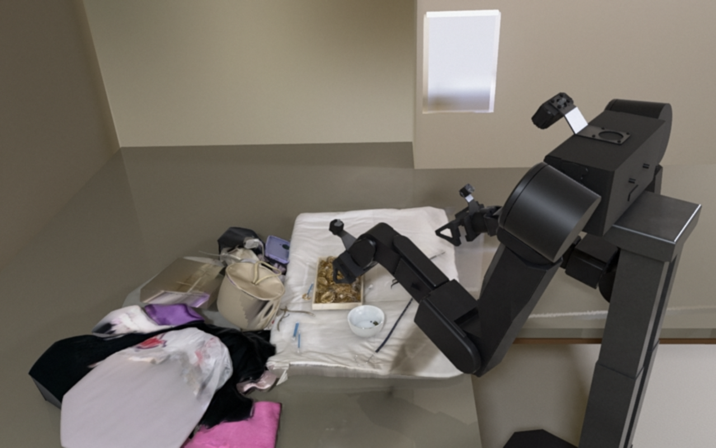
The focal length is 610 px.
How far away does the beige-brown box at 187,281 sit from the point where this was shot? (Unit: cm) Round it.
approx. 147 centimeters
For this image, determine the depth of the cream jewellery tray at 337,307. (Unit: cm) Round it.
approx. 151 centimeters
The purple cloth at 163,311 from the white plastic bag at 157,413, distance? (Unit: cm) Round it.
approx. 27 centimeters
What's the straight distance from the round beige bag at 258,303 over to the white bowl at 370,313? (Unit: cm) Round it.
approx. 27 centimeters
